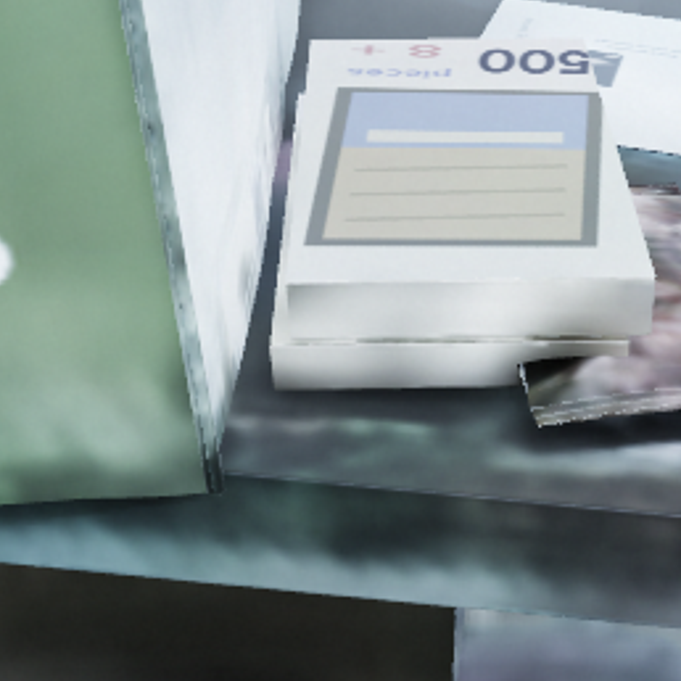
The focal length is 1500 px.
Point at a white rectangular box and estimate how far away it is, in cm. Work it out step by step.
Location: (502, 201)
Edge pixels: (285, 215), (635, 211)
Size in the image = √((635 − 285)² + (215 − 211)²) = 350 px
Physical size ≈ 12.8 cm
Distance = focal length × physical size / size in the image = 1500 × 12.8 / 350 = 54.9 cm
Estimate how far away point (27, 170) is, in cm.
42.8
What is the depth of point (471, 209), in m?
0.548
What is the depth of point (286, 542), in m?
0.511
